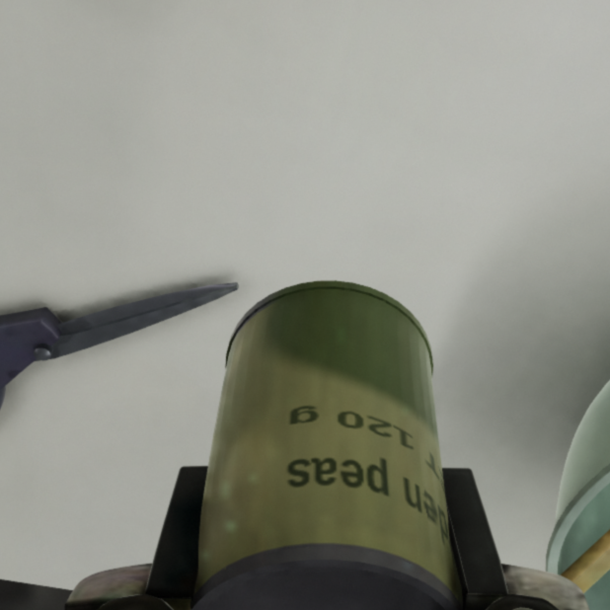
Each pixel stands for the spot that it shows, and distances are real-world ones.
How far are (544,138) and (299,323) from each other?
190 mm

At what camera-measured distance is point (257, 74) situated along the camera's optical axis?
30.3cm

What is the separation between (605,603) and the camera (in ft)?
1.222

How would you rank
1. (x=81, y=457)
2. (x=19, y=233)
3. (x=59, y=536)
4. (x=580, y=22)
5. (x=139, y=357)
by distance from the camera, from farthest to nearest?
(x=59, y=536), (x=81, y=457), (x=139, y=357), (x=19, y=233), (x=580, y=22)

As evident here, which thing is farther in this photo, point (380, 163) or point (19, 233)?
point (19, 233)

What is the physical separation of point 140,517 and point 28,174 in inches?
8.20

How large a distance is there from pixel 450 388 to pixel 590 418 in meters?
0.074

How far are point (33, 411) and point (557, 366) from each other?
24.1 centimetres

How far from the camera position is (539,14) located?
0.286 metres

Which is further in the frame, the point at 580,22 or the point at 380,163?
the point at 380,163

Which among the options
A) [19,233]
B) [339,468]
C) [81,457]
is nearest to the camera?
[339,468]

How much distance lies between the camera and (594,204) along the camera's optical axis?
0.332 meters

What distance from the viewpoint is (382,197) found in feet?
1.093

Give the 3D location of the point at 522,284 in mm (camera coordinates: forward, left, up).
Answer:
(358, -89, 8)

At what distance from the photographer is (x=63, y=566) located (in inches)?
19.40

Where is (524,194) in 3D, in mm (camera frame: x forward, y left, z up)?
(330, -83, 42)

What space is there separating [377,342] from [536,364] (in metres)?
0.247

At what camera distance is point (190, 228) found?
345mm

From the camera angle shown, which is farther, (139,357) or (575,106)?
(139,357)

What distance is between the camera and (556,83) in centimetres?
30.1

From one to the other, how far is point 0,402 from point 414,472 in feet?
0.991

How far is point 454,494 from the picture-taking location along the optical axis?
5.88 inches

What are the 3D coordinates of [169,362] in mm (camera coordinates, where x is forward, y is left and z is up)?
(391, 60, -26)
